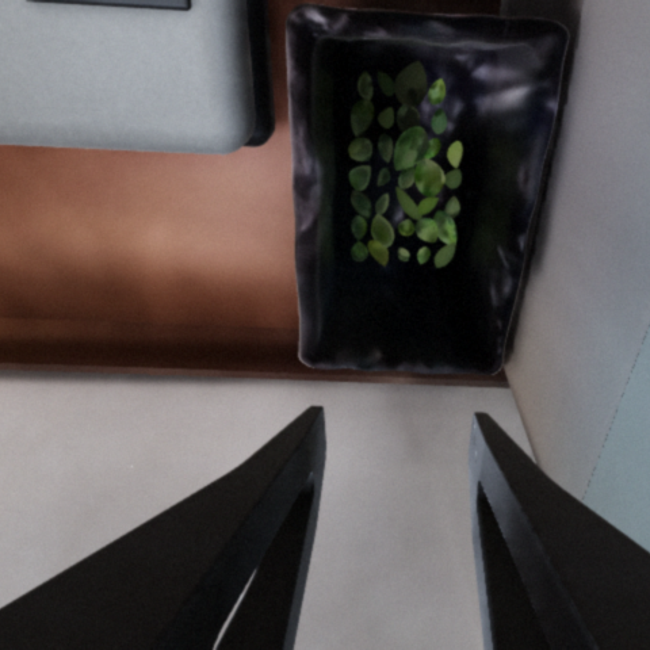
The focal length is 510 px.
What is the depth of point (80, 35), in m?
0.474
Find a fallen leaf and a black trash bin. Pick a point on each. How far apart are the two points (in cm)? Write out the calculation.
Fallen leaf: pixel (416, 87), depth ≈ 50.4 cm
Black trash bin: pixel (488, 260), depth ≈ 51.1 cm
Difference in the image plane ≈ 18.6 cm
Depth difference = 51.1 − 50.4 = 0.7 cm
Total distance = √(difference in the image plane² + depth difference²) = √(18.6² + 0.7²) = 18.6 cm
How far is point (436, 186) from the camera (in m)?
0.556
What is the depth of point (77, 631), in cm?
4.5
